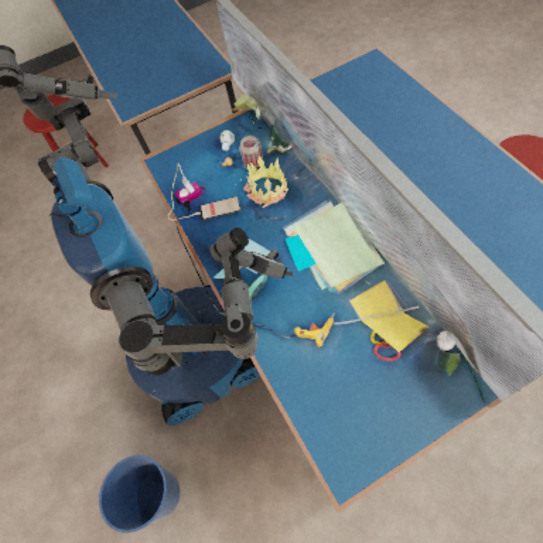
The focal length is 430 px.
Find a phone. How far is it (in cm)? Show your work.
Position in the image: (234, 202)
Edge pixels: (200, 213), (238, 203)
Size in pixels = sqrt((238 - 200)^2 + (213 - 203)^2) = 39 px
Real size ≈ 15.6 cm
Distance from the camera = focal length * real size / size in pixels = 430 * 15.6 / 39 = 172.0 cm
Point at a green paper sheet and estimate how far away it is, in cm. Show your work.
Position in the image: (344, 253)
Edge pixels: (314, 260), (362, 230)
Size in pixels = sqrt((362 - 314)^2 + (260 - 230)^2) = 57 px
Real size ≈ 21.2 cm
Distance from the camera = focal length * real size / size in pixels = 430 * 21.2 / 57 = 159.9 cm
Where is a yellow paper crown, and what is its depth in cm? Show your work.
Position in the image: (255, 174)
Edge pixels: (247, 179), (286, 184)
Size in pixels = sqrt((286 - 247)^2 + (184 - 179)^2) = 39 px
Real size ≈ 15.7 cm
Distance from the camera = focal length * real size / size in pixels = 430 * 15.7 / 39 = 173.1 cm
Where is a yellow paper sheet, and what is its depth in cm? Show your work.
Position in the image: (403, 331)
Edge pixels: (383, 338), (404, 312)
Size in pixels = sqrt((404 - 383)^2 + (338 - 312)^2) = 33 px
Real size ≈ 11.4 cm
Distance from the camera = focal length * real size / size in pixels = 430 * 11.4 / 33 = 148.5 cm
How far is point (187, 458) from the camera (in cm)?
199.6
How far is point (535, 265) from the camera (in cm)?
147.7
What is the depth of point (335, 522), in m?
1.81
